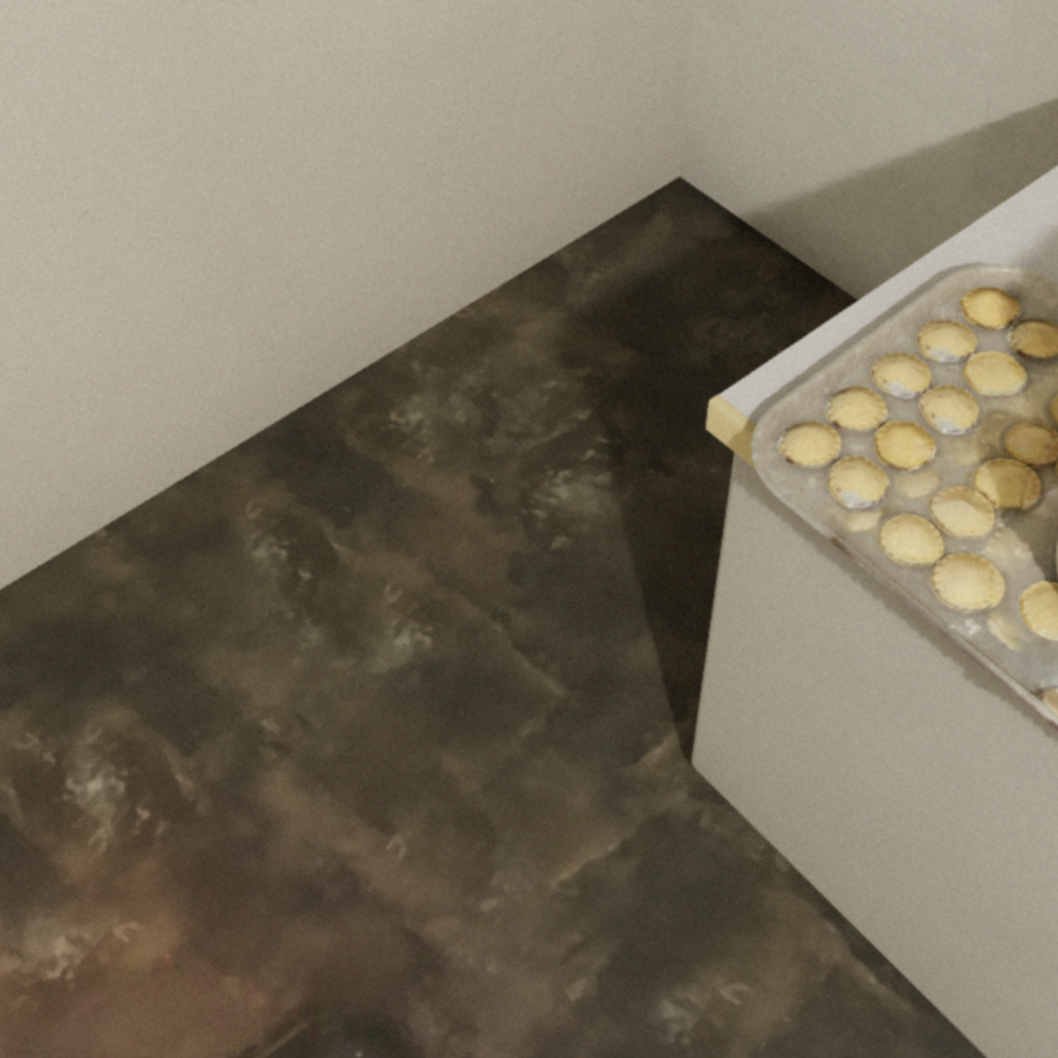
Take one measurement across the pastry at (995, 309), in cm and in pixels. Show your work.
Real span ~ 5.5 cm
Opposite edges: (962, 309), (1020, 309)
Span in the image = 1020 - 962 = 58 px
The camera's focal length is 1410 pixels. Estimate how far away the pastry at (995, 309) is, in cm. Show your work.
Distance = focal length * real span / span in the image = 1410 * 5.5 / 58 = 133.7 cm
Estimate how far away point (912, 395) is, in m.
1.330
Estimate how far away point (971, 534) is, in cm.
122.8
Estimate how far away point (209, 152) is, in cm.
199.7
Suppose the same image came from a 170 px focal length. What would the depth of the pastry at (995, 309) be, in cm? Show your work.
Distance = focal length * real span / span in the image = 170 * 5.5 / 58 = 16.1 cm
